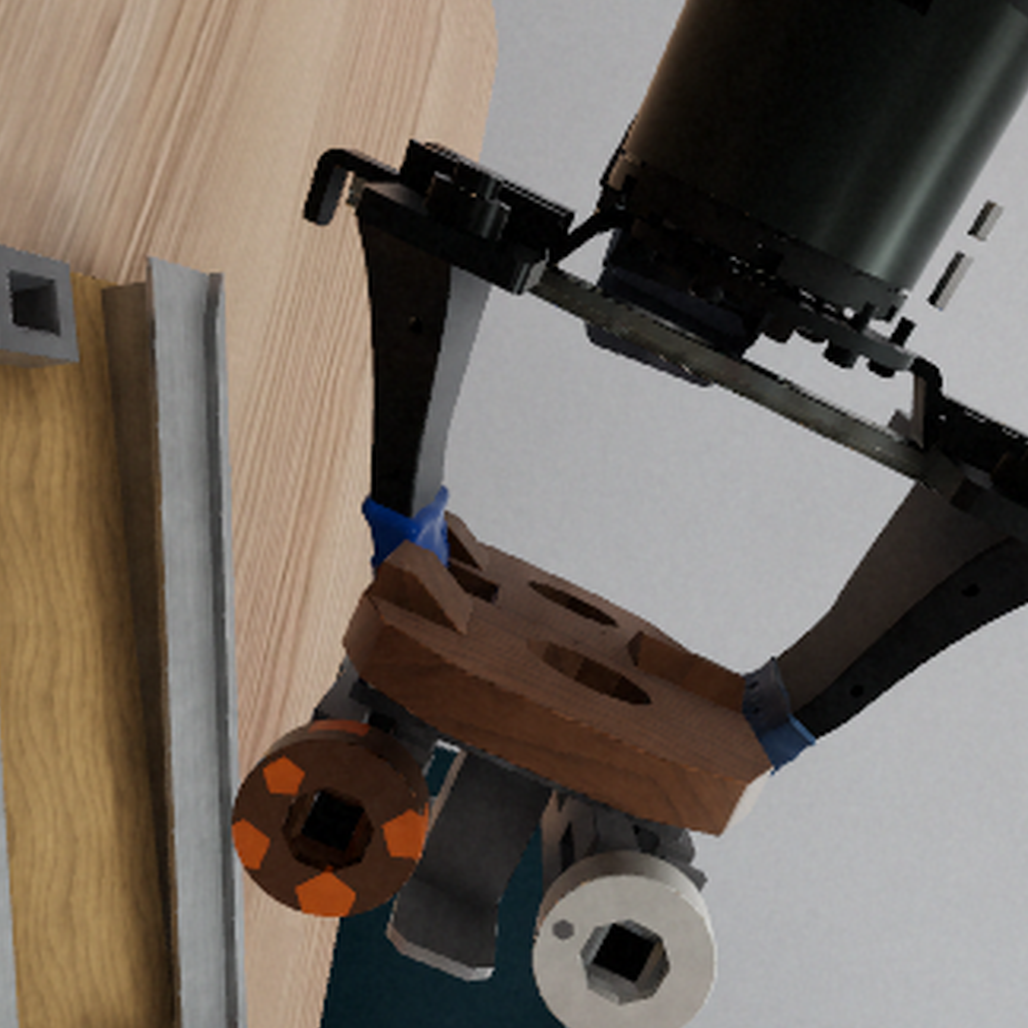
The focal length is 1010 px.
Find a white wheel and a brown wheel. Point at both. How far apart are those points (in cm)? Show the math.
White wheel: pixel (642, 947), depth ≈ 18.4 cm
Brown wheel: pixel (299, 810), depth ≈ 17.4 cm
Difference across the image ≈ 6.6 cm
Depth difference = 18.4 - 17.4 = 1.0 cm
Total distance = √(difference across the image² + depth difference²) = √(6.6² + 1.0²) = 6.7 cm
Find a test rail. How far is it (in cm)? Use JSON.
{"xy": [55, 943], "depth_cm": 30.4}
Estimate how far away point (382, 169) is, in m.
0.180
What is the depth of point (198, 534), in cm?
32.6
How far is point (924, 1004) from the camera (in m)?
1.248
